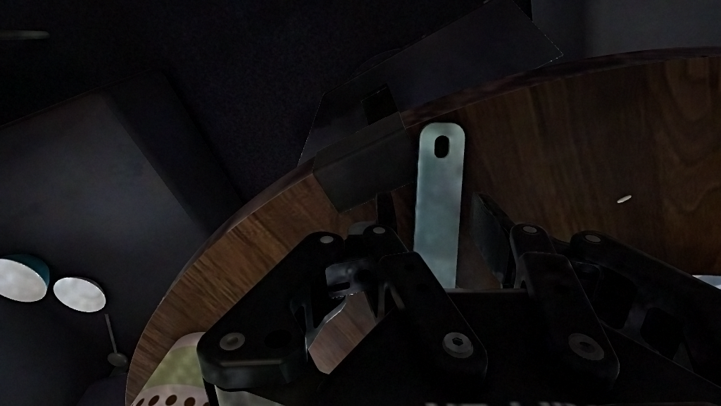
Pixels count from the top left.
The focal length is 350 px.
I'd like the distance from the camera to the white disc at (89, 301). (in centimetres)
Around 118.3 cm

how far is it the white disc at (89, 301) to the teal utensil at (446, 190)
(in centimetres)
Around 144.1 cm

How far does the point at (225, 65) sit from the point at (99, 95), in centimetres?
Around 41.1 cm

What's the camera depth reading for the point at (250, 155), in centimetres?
Around 132.9 cm

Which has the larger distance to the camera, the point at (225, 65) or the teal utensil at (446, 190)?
The point at (225, 65)

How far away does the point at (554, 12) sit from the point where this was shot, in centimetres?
Around 91.0 cm

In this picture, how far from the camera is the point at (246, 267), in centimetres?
Around 20.9 cm

